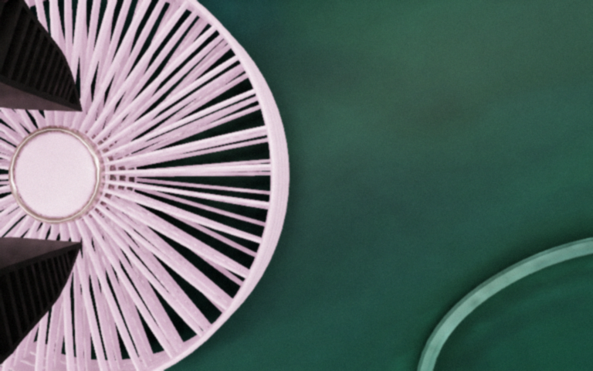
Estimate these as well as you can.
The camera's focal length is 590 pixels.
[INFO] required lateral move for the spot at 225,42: Right
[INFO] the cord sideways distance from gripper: Right 15.3 cm
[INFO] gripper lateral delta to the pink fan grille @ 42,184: Left 0.3 cm
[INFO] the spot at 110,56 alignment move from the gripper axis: Right 1.4 cm, up 3.9 cm
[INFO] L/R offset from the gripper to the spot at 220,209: Right 4.7 cm
